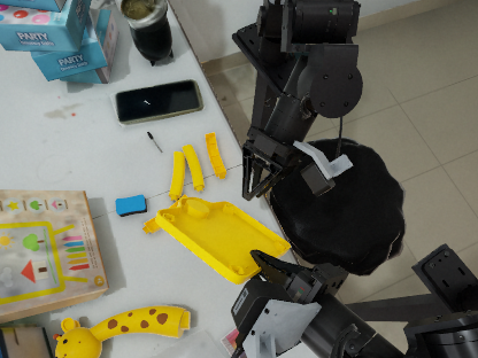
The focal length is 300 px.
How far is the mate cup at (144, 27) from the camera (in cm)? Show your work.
True size ~ 7.5 cm
Edge pixels: (131, 33), (167, 19)
Size in pixels = sqrt((167 - 131)**2 + (33 - 19)**2) = 39 px
Depth = focal length * true size / size in pixels = 300 * 7.5 / 39 = 57.7 cm
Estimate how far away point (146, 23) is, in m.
0.541
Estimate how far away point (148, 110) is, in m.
0.601
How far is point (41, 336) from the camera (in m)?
0.457
